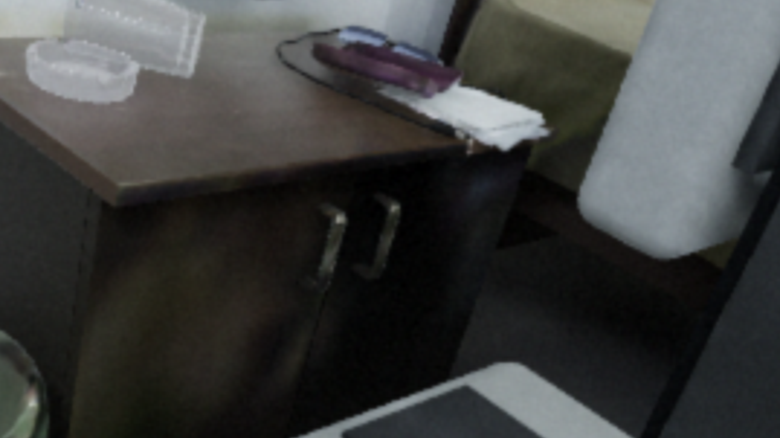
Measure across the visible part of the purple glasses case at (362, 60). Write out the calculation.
True size ~ 15.7 cm
Edge pixels: (310, 46), (451, 86)
Size in pixels = sqrt((451 - 310)**2 + (86 - 46)**2) = 147 px
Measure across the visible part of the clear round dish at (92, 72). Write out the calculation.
True size ~ 9.4 cm
Edge pixels: (26, 59), (135, 81)
Size in pixels = sqrt((135 - 26)**2 + (81 - 59)**2) = 111 px
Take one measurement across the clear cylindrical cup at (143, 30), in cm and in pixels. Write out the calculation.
True size ~ 13.0 cm
Edge pixels: (67, 6), (199, 48)
Size in pixels = sqrt((199 - 67)**2 + (48 - 6)**2) = 139 px
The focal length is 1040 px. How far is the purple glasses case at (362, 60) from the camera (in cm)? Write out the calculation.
Depth = focal length * true size / size in pixels = 1040 * 15.7 / 147 = 111.1 cm
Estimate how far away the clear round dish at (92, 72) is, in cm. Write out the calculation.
Depth = focal length * true size / size in pixels = 1040 * 9.4 / 111 = 88.1 cm
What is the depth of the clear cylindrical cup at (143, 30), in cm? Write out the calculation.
Depth = focal length * true size / size in pixels = 1040 * 13.0 / 139 = 97.3 cm
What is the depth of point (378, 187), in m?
1.03
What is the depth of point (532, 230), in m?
2.02
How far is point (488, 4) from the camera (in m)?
1.30
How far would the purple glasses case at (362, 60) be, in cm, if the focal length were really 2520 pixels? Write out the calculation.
Depth = focal length * true size / size in pixels = 2520 * 15.7 / 147 = 269.1 cm
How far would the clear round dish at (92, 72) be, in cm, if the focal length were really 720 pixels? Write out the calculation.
Depth = focal length * true size / size in pixels = 720 * 9.4 / 111 = 61.0 cm
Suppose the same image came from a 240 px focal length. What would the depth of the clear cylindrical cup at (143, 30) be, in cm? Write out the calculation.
Depth = focal length * true size / size in pixels = 240 * 13.0 / 139 = 22.4 cm
